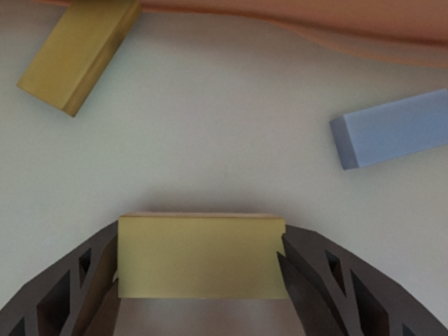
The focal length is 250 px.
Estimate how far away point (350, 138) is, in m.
0.125
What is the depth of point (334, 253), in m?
0.076
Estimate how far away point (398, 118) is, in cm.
12.7
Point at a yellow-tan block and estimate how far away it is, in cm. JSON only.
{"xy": [238, 257], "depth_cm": 8.4}
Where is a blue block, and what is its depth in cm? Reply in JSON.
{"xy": [356, 132], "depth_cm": 12.5}
